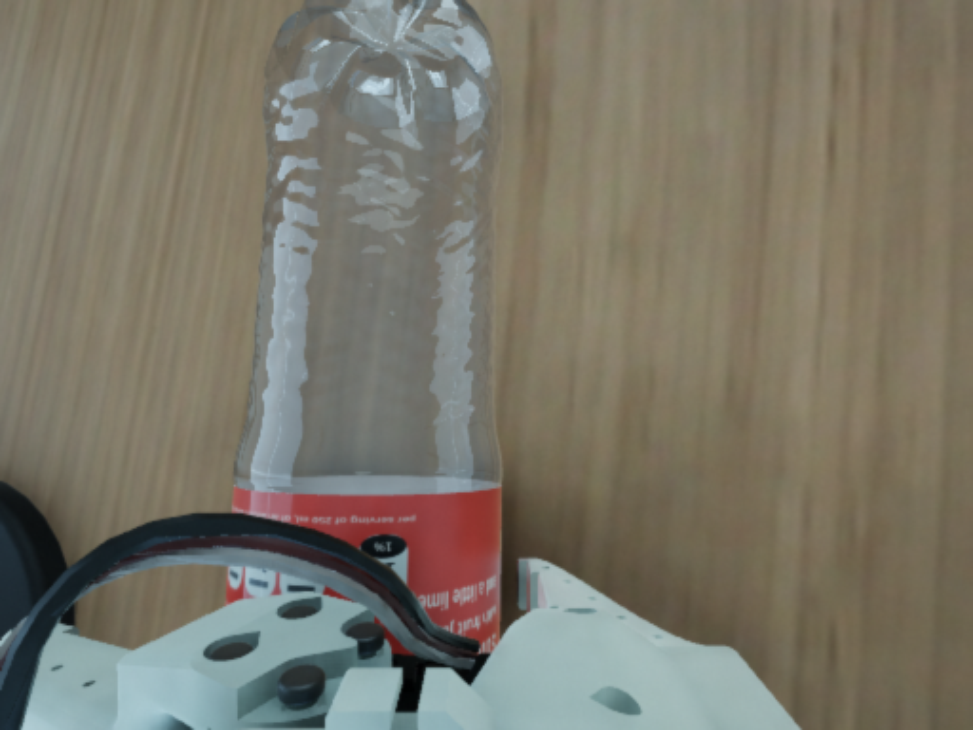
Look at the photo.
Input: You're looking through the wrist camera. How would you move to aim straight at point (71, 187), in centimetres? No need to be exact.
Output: left 16 centimetres; up 12 centimetres
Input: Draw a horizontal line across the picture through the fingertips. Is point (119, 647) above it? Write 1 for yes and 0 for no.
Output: 0
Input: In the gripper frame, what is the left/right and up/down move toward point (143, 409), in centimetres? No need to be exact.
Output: left 12 centimetres; up 3 centimetres
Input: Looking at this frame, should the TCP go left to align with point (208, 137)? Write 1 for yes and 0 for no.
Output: 1
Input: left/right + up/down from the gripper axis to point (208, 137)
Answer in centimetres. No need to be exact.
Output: left 10 centimetres; up 14 centimetres
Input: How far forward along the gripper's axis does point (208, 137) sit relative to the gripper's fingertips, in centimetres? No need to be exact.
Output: approx. 7 centimetres
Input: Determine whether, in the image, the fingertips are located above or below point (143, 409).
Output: below
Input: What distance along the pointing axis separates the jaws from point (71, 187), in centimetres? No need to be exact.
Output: approx. 9 centimetres
